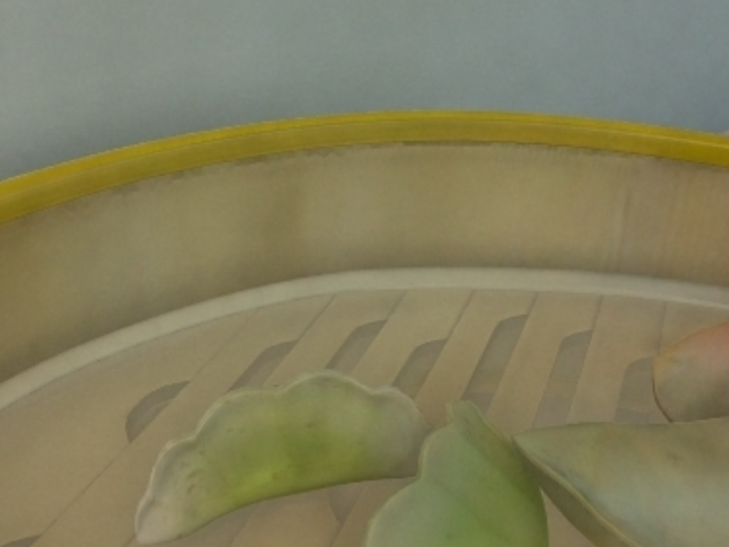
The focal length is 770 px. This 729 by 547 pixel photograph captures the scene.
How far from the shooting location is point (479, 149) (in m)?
0.16

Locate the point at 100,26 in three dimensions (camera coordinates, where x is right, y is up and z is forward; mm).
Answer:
(-52, 49, 150)

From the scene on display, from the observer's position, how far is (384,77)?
7.93 inches

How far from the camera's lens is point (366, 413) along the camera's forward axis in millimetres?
117

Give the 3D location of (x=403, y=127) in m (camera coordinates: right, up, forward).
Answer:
(0.008, 0.030, 0.154)

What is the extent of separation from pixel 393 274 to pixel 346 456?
2.32 inches

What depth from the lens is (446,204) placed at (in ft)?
0.55

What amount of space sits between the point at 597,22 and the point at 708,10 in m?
0.07

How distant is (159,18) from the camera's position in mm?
157

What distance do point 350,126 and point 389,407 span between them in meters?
0.06

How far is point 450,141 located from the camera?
0.16 metres

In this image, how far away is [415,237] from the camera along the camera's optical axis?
0.17m

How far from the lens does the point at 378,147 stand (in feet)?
0.52

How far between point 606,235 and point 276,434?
93 millimetres

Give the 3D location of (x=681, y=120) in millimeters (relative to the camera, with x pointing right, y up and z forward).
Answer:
(130, 63, 311)

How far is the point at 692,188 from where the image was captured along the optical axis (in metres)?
0.16
